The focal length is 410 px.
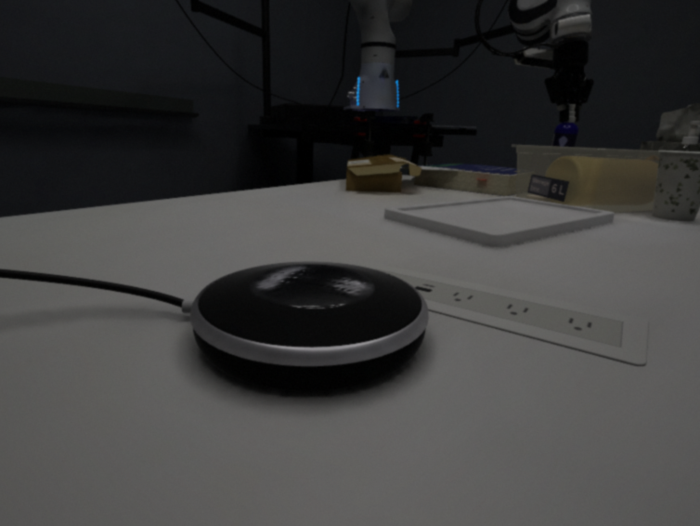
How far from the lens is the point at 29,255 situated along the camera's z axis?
1.212 ft

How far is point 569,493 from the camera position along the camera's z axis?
0.141m

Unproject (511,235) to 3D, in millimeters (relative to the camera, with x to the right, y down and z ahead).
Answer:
(186, -32, 472)

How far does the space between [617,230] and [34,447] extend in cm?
67.7

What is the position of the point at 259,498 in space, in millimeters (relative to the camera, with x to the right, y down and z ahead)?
(-30, 77, 134)

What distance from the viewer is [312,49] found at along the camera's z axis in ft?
8.006

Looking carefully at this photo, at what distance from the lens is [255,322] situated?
196 millimetres

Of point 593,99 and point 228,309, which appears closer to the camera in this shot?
point 228,309

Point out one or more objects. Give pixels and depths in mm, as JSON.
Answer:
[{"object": "paper cup", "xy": [676, 181], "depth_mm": 665}, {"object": "blue spray bottle", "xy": [570, 134], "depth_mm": 972}, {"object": "clear pump bottle", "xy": [686, 142], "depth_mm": 860}, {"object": "white rectangular slab", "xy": [498, 224], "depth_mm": 540}, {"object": "black round speaker puck", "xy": [369, 312], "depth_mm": 209}, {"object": "brown cardboard box", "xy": [363, 171], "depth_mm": 845}]

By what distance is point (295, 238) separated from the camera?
46.7 cm

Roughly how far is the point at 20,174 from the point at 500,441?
5.464 feet

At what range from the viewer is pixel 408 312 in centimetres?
21.8

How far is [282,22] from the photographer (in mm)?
2193

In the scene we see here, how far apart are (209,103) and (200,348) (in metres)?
1.949

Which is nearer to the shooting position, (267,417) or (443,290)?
(267,417)

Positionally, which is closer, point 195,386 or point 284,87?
point 195,386

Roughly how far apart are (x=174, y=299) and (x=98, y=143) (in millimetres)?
1575

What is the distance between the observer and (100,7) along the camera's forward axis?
1439 millimetres
